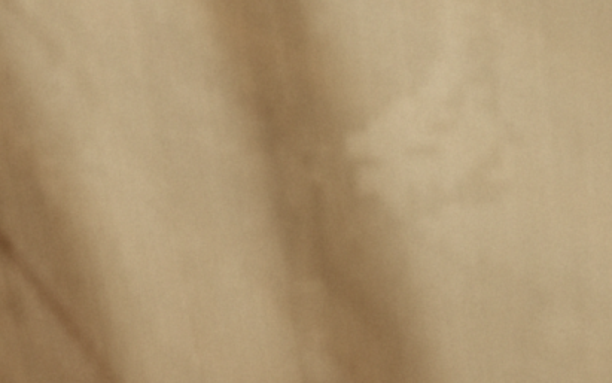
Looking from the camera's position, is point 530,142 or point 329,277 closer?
point 530,142

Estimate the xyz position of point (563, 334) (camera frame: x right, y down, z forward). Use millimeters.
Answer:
(75, 42, 718)

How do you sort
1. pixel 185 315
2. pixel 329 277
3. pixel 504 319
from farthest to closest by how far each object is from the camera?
pixel 185 315 > pixel 329 277 > pixel 504 319

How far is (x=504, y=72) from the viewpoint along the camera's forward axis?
68.2 cm

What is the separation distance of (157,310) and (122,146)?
66 millimetres

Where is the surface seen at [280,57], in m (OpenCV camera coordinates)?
(-0.008, -0.041, 0.748)

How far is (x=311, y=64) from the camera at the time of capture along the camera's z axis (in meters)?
0.74

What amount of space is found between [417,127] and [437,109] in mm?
12

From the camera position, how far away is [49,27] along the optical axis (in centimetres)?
82.5

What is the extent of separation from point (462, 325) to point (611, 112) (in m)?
0.11

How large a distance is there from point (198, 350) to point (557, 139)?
0.22 m

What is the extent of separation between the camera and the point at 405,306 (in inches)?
30.06

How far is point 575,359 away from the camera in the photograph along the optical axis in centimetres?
72.0

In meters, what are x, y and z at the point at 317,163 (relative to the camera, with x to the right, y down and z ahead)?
(0.004, -0.009, 0.760)

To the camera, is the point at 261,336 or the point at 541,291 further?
the point at 261,336

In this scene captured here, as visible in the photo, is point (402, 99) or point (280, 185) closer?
point (402, 99)

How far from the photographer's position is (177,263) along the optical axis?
0.84 meters

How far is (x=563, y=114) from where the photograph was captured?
674 mm

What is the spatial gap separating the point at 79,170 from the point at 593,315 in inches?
8.79

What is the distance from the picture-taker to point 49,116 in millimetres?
851

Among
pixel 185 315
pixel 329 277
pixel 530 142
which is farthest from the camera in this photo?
pixel 185 315

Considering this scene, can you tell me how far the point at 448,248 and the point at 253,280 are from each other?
0.10 metres

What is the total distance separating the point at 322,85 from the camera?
740 millimetres
